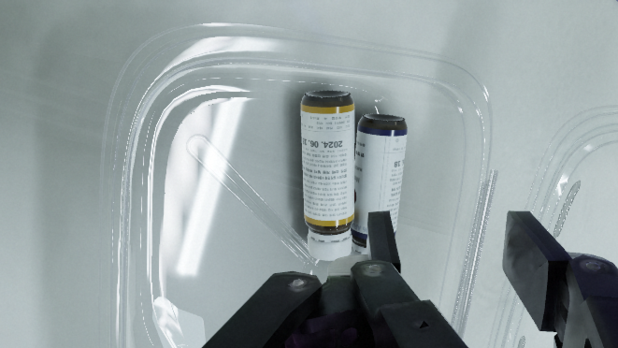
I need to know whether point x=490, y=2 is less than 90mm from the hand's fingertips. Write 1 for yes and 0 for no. 0
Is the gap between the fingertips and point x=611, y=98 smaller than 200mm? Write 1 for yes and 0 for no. 0
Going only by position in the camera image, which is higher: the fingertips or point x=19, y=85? point x=19, y=85
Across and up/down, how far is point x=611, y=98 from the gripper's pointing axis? right by 150mm and up by 12mm
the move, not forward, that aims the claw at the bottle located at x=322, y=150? left by 42mm and up by 12mm
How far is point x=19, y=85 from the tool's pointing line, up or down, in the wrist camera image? up by 45mm
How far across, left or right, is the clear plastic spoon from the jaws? left by 72mm
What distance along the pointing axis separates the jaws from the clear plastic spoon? 70mm
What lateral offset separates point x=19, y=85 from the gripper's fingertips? left by 150mm
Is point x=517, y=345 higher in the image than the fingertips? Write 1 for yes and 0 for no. 0
